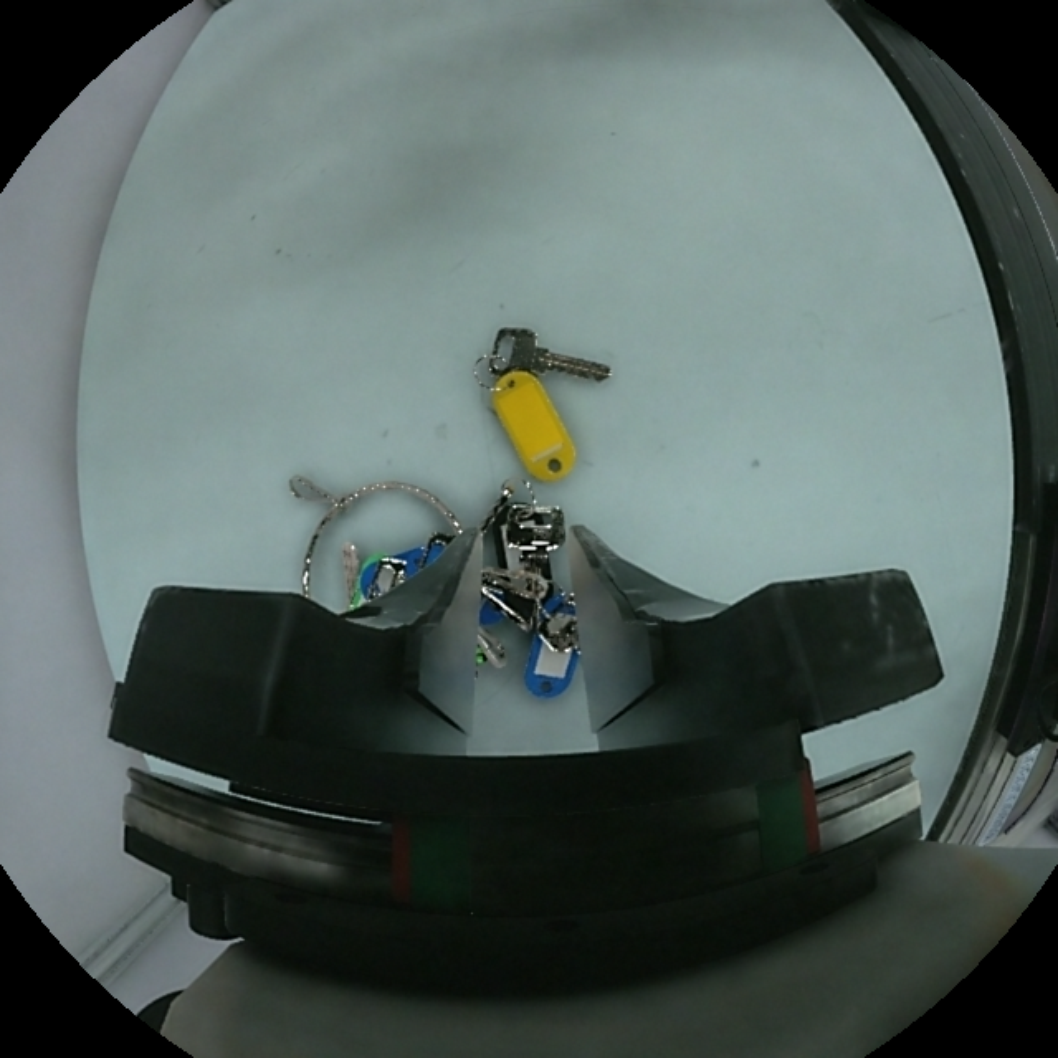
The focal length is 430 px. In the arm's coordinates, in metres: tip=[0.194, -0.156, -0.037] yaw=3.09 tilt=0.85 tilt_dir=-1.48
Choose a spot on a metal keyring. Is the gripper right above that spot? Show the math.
Metal keyring: pixel (351, 496)
Going straight down, the gripper lands at: (538, 512)
Gap right in the picture ≈ -0.086 m
Gap up in the picture ≈ 0.010 m
Picture right, in the arm's axes = (cos(yaw), sin(yaw)) = (cos(3.09), sin(3.09)) = (-0.999, 0.052)
Picture up, in the arm's axes = (-sin(yaw), cos(yaw)) = (-0.052, -0.999)
Move = gap right × picture right + gap up × picture up = -0.086 × (-0.999, 0.052) + 0.010 × (-0.052, -0.999) = (0.085, -0.014) m
New position = tip + move = (0.194, -0.156) + (0.085, -0.014) = (0.279, -0.170) m
Distance to move = √(0.085² + (-0.014)²) = 0.086 m
Lined up (within 0.02 m)? 0.086 ≥ 0.02, so no
